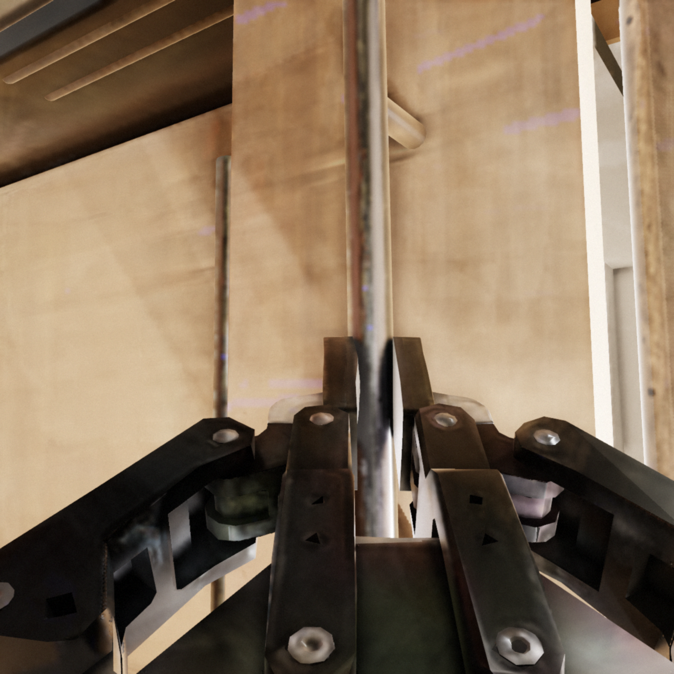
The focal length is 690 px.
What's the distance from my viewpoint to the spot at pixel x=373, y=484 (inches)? Around 6.6 inches.
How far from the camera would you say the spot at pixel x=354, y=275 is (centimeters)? 17.7 centimeters from the camera.
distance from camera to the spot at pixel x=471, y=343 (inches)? Somewhere near 7.6 inches.
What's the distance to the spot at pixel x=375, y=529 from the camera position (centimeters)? Maybe 16.7 centimeters.
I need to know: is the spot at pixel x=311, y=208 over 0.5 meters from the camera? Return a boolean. False
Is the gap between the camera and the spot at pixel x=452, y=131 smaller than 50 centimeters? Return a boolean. True
